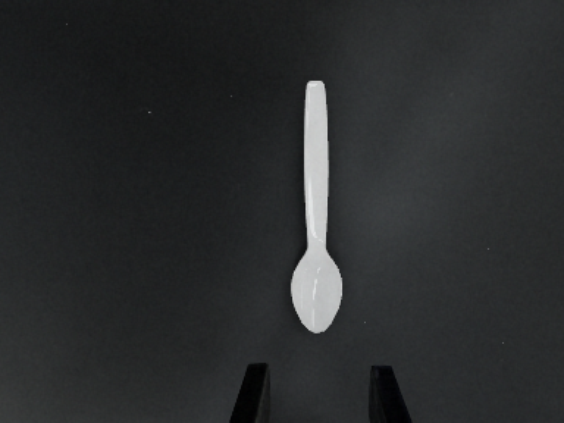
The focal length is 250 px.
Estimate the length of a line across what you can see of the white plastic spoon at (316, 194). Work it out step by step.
True size ≈ 14.8 cm
Edge pixels: (316, 81), (316, 333)
Apparent size = 333 − 81 = 252 px
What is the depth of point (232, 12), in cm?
12.2
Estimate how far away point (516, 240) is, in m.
0.154
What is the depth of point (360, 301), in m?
0.169
